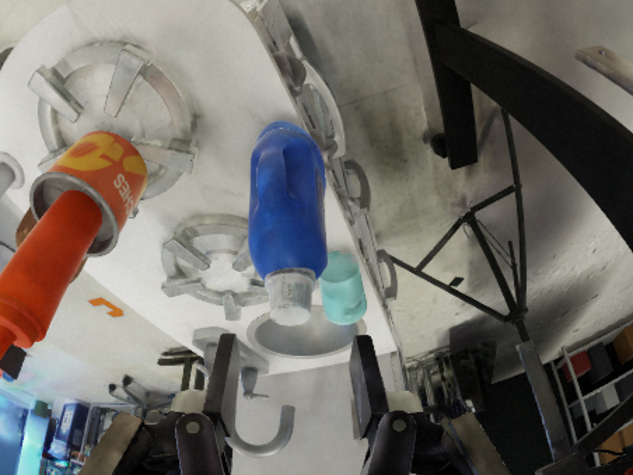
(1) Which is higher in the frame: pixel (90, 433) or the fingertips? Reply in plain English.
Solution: In the frame, the fingertips appear higher than pixel (90, 433).
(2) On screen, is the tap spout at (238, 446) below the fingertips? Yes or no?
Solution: Yes.
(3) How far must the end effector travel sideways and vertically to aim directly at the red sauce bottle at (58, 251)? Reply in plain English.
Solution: Approximately 117 mm left and 33 mm up.
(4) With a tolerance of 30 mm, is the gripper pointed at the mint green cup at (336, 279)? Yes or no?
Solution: no
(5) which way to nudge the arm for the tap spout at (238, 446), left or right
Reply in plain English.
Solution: I'd say left.
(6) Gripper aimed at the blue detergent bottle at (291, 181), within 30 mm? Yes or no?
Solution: no
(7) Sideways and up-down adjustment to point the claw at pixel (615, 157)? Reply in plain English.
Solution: Correction is 248 mm right and 76 mm up.
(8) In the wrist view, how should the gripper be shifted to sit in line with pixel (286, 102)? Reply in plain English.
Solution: Shift 6 mm left and 79 mm up.
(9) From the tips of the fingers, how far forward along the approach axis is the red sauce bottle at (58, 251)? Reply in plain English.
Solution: Close to 19 mm.
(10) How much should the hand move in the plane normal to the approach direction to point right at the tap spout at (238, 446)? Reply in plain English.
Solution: It's 72 mm left and 317 mm down.
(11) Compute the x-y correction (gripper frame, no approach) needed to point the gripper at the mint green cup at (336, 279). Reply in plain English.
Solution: It's 37 mm right and 70 mm down in the gripper's frame.
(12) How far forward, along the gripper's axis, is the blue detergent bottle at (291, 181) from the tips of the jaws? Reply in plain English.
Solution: 77 mm.
